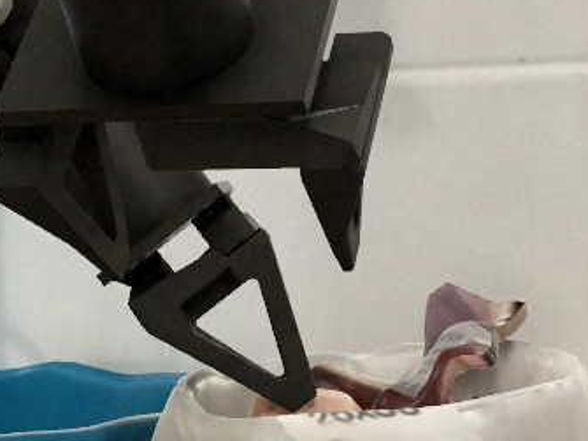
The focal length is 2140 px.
> Less than 1800 millimeters between the lens and the spot at (213, 199)? Answer yes or no.
yes
> Check whether the spot at (134, 308) lies at a greater depth than the spot at (241, 109). Answer yes or no.
yes
> depth from camera for the spot at (18, 37)
Use mm.
approximately 941 millimeters
> Looking at this photo, is the spot at (525, 404) or the spot at (455, 290) farther from where the picture was taken?
the spot at (455, 290)
> If you measured straight from the spot at (525, 404) to the spot at (18, 37) with a ruler, what would you get (mm)?
approximately 272 millimeters
> I want to know how far the spot at (444, 299) is from the camera. Use mm.
approximately 1066 millimeters
